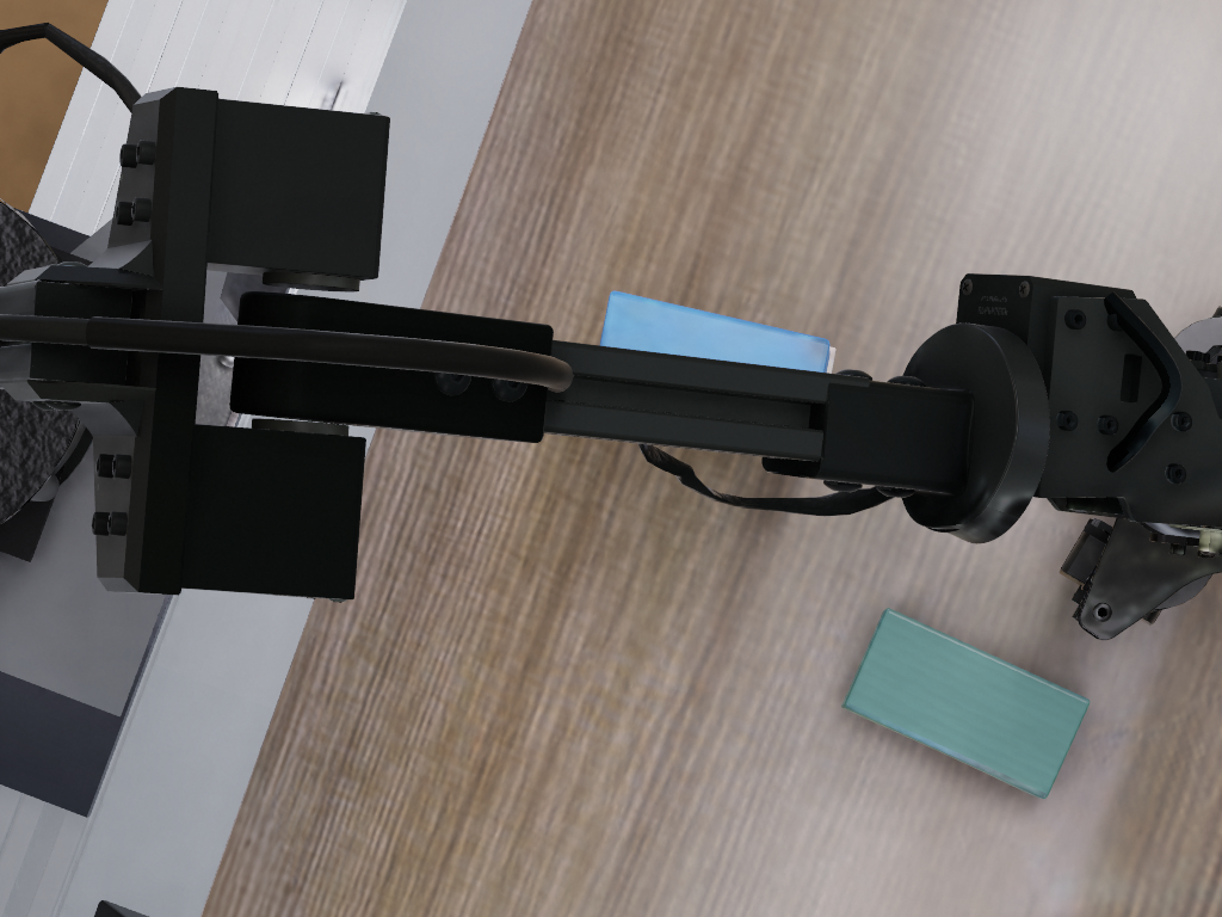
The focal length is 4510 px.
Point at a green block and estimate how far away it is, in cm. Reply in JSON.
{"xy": [963, 722], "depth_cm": 123.7}
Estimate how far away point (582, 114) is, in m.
1.279
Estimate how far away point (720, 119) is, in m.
1.277
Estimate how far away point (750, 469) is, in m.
1.273
